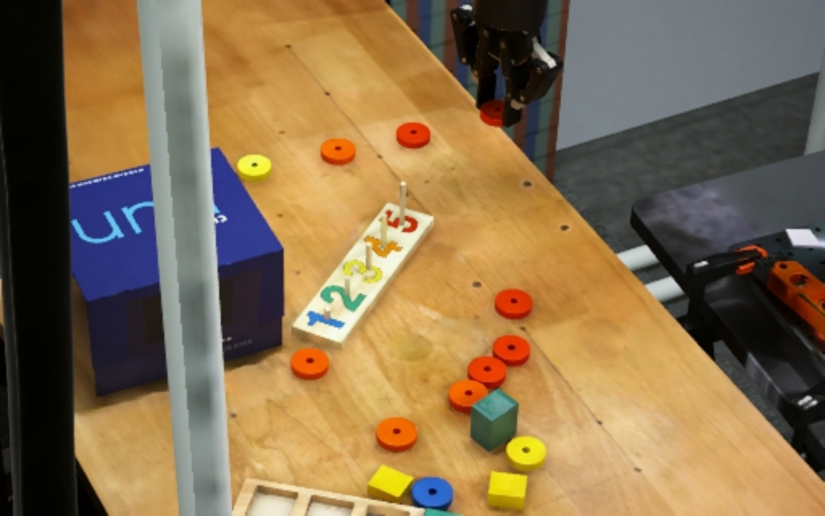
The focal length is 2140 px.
Measure the width of the orange disc at (x=315, y=365) from the image. Report lengths in cm. Answer in a sentence.
My estimate is 4cm.
In the real world, how wide is the green block at (x=489, y=413) (cm)? Tell me briefly.
Best guess: 6cm.
Determine the physical width of the red disc at (x=511, y=347). Report lengths in cm. Tell me briefly.
Roughly 4cm.
